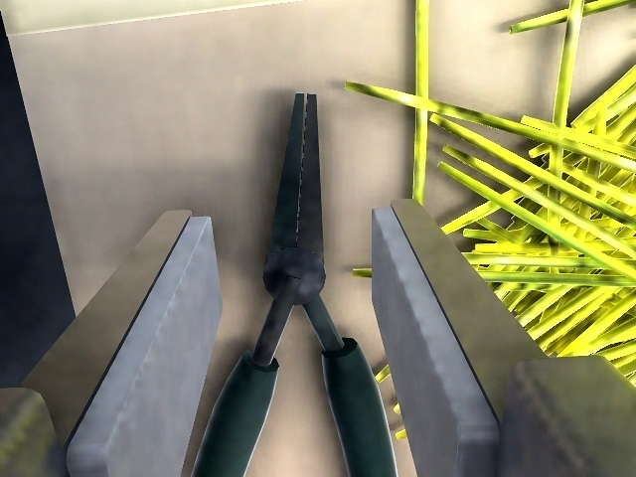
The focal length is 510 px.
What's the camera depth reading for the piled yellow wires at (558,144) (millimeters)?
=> 95
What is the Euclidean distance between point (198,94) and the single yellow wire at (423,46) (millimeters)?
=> 43
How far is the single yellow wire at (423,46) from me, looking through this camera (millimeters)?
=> 91
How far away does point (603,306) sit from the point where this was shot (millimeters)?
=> 109
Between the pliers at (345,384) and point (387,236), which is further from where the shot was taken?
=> pliers at (345,384)
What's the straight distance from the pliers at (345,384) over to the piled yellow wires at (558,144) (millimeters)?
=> 62
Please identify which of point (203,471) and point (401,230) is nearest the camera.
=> point (401,230)
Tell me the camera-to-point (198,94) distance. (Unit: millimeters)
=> 95
